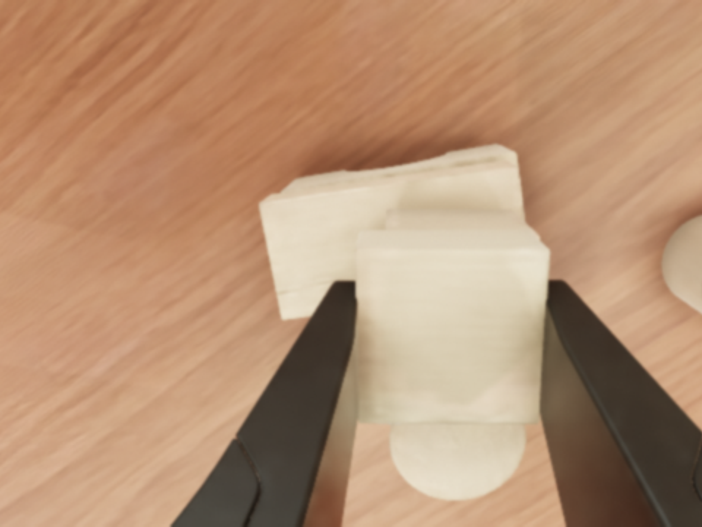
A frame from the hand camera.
Operator: What depth does the camera see the wooden arch block @ <446, 158> at? Reply in plain English.
Robot: From the viewpoint of this photo, the wooden arch block @ <446, 158> is 16.9cm away.
Operator: What depth does the camera see the point at <290, 501> at? Reply in plain English.
Robot: From the viewpoint of this photo, the point at <290, 501> is 6.7cm away.
Operator: What depth does the camera see the point at <209, 226> at? Reply in plain English.
Robot: From the viewpoint of this photo, the point at <209, 226> is 19.6cm away.
